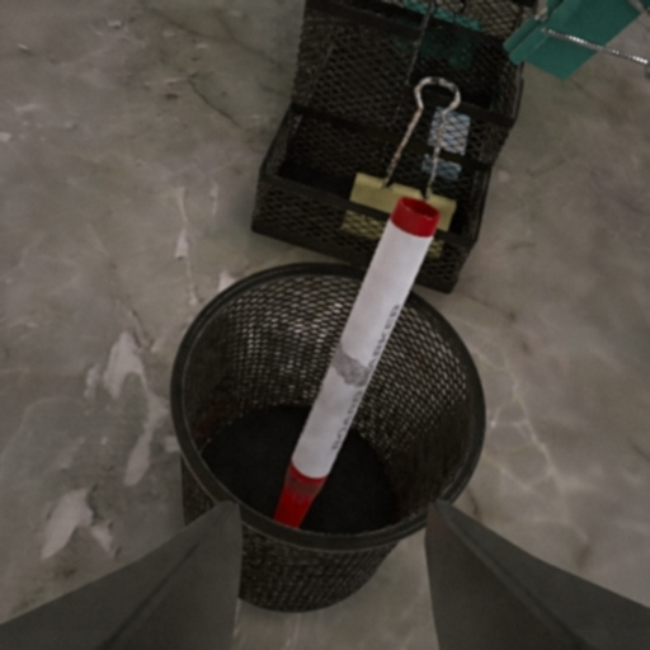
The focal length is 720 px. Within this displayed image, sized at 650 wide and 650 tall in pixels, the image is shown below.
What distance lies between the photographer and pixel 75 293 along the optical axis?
31.9cm

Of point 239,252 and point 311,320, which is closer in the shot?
point 311,320

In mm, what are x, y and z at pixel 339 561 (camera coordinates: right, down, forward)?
(4, 67, 204)

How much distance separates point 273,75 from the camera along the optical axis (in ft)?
1.375

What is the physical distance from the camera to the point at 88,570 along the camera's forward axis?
258 millimetres

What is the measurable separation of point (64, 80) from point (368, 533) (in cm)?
31.5

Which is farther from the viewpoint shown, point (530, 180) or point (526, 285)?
point (530, 180)

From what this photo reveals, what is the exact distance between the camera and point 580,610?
66 mm

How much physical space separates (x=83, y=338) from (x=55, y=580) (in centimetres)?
10.0

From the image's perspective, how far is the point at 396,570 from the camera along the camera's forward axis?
0.906ft

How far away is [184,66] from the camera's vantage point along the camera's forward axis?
1.348ft

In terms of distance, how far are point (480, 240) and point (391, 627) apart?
0.198 m

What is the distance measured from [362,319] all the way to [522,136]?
0.847 ft

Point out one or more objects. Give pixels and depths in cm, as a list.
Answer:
- white marker (338,389): 22.9 cm
- black mesh desk organizer (312,172): 37.8 cm
- teal binder clip (582,22): 22.1 cm
- black mesh pen cup (347,541): 18.0 cm

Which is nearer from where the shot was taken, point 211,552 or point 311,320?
point 211,552

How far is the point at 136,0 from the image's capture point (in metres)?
0.436

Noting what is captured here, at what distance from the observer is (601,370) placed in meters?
0.343

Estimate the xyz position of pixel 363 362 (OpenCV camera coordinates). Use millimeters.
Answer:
(12, 12, 223)
